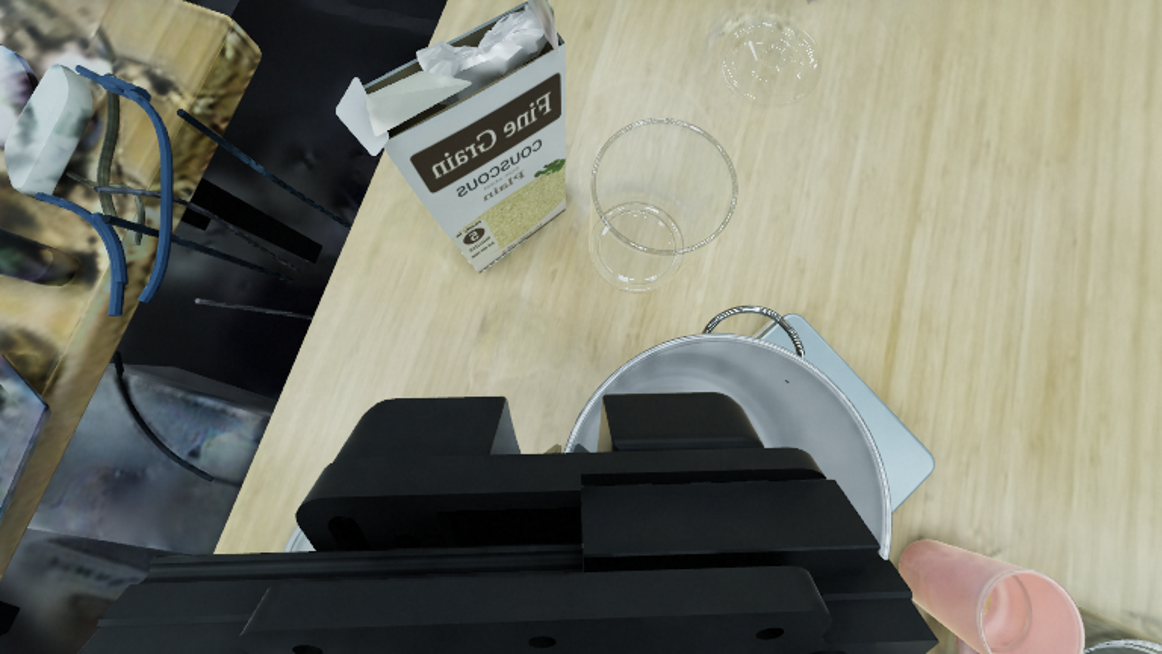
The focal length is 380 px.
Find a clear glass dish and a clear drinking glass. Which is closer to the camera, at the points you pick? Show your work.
Clear glass dish: pixel (751, 58), depth ≈ 34.3 cm
Clear drinking glass: pixel (658, 165), depth ≈ 27.3 cm
Compare the depths: 27.3 < 34.3
Closer: clear drinking glass
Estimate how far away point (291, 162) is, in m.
1.175
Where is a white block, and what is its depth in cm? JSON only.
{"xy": [41, 149], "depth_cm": 37.2}
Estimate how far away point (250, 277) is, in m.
1.114
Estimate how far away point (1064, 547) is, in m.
0.289
